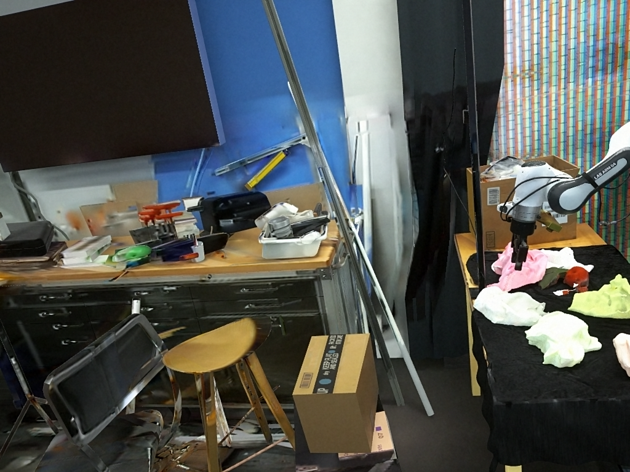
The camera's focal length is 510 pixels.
How much distance separates the camera from the metal rail at column 348, row 243?

232 cm

What's the depth to the hex keys at column 158, row 209?

260 cm

At what distance from the camera does the yellow-green cloth at column 619, row 301 appear?

161 cm

The spot at column 313, row 435 is how far from the camera?

168 cm

Which sits further from the lens, the brown cardboard box at column 343, row 381 or the stool at column 197, row 362?

the stool

How far away from the viewer does the spot at column 397, row 342 sit?

259 cm

